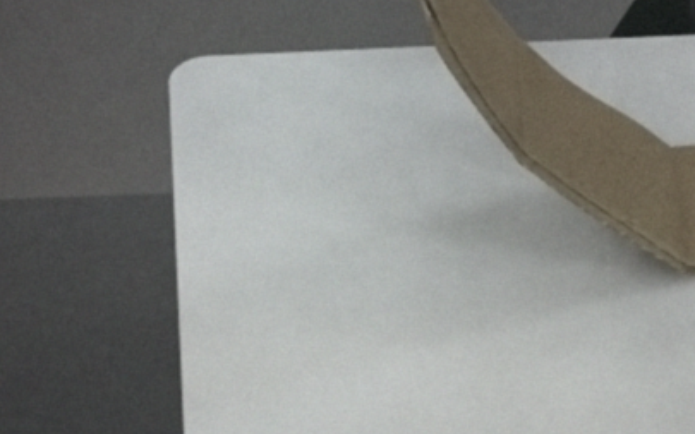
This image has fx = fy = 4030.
1. Looking at this photo, what's the depth of the spot at (x=419, y=246)?
about 3.53 m
2. How far are the spot at (x=589, y=156) and the spot at (x=524, y=373) from each other?
about 0.21 m
3. From the camera, how far is the spot at (x=510, y=81)?
about 3.45 m
4. What's the z-distance of the spot at (x=589, y=156) from the camera?
about 3.48 m
5. Guess how far the spot at (x=33, y=289) is from the lens.
about 4.71 m
6. How far is it from the spot at (x=33, y=289) over to the spot at (x=419, y=246)?
about 1.26 m
7. Verify: the spot at (x=524, y=373) has smaller depth from the camera than the spot at (x=55, y=379). Reply YES or NO.
YES
8. Tell me the distance between the camera and the spot at (x=474, y=86).
about 3.36 m
